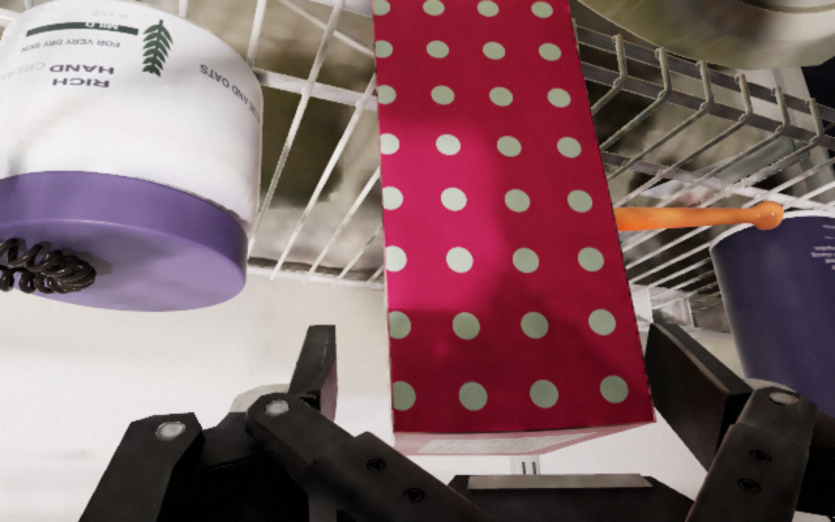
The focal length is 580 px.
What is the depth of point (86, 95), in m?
0.183
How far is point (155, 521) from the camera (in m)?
0.083
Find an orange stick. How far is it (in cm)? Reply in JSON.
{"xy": [693, 218], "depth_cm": 35.4}
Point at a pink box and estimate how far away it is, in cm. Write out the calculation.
Location: (552, 313)
Endpoints: (382, 230), (615, 221)
Span in the image = √((615 - 382)² + (230 - 221)²) = 233 px
Actual span ≈ 6.7 cm
Depth = focal length × actual span / span in the image = 580 × 6.7 / 233 = 16.7 cm
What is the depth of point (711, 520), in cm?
7.9
